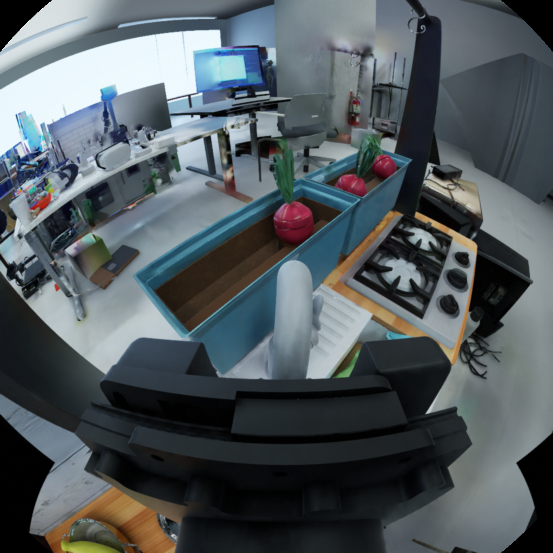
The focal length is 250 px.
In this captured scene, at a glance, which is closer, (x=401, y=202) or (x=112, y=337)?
(x=401, y=202)

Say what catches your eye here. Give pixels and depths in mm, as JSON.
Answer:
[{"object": "work chair", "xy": [304, 108], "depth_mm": 1483}, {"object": "gray faucet", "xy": [296, 301], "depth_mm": 123}, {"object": "white cup", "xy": [21, 204], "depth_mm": 581}, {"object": "flat carton", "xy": [125, 257], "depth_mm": 1333}, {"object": "floor cables", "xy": [470, 353], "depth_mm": 830}, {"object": "red radish plant", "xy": [299, 223], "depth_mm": 278}]

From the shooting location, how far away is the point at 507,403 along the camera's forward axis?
2.105 feet

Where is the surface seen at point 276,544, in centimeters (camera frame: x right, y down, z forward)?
(0.0, 5.0, 2.6)

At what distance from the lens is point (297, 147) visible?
1794 mm

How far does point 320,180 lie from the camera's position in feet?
1.208

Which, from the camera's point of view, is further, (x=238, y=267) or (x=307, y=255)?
(x=238, y=267)

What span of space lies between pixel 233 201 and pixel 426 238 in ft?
4.994

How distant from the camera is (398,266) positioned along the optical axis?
41.3 cm

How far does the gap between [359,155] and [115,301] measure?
132.0cm

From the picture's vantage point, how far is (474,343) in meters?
0.867

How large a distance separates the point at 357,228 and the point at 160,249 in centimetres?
135.1

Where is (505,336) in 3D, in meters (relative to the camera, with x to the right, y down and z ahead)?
(1.208, 0.318, 0.868)

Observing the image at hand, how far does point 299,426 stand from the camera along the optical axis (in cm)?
3.4

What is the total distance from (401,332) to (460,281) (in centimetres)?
17.1

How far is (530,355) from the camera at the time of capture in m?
0.761

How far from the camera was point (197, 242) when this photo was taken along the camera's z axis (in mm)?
253

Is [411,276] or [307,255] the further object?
[411,276]
